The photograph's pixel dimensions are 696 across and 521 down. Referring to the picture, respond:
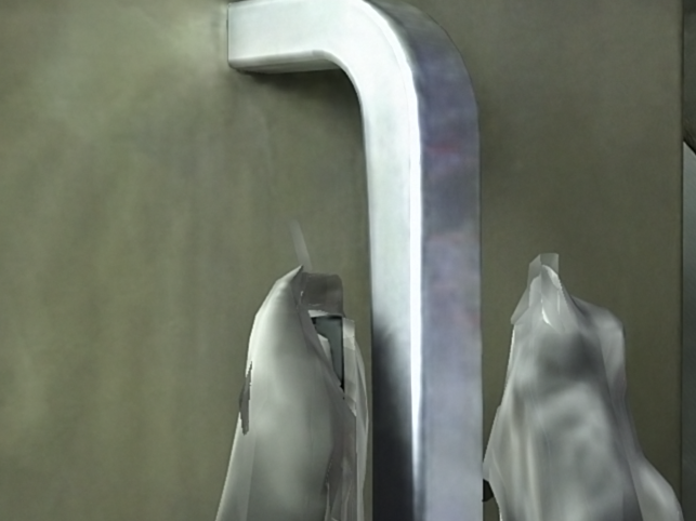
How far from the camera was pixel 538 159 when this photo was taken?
17.2 centimetres

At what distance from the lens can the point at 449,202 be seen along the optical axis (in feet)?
0.367

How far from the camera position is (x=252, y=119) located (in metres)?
0.136

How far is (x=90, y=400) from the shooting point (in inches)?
4.79

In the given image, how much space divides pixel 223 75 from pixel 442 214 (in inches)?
1.41

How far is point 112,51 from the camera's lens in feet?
0.403

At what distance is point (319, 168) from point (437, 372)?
41 mm

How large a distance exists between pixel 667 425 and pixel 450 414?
0.095 m

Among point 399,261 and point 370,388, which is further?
point 370,388

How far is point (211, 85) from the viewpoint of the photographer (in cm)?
13.2

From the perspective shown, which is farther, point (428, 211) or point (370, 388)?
point (370, 388)

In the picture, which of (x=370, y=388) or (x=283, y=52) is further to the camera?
(x=370, y=388)

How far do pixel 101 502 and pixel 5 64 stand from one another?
46 mm

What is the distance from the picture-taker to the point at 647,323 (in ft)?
0.628

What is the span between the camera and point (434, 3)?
0.156 m

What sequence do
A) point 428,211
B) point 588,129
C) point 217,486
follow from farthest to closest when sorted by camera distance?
point 588,129, point 217,486, point 428,211

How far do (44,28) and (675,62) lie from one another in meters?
0.117

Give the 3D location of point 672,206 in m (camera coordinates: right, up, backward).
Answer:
(0.055, 0.009, -0.196)

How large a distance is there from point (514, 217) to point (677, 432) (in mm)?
56

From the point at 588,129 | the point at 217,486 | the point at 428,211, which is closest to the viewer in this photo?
the point at 428,211

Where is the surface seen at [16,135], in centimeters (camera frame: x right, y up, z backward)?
(-3.3, 1.2, -11.5)

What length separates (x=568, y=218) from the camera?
0.580 feet

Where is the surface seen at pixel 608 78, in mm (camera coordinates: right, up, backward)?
(41, 29, -183)
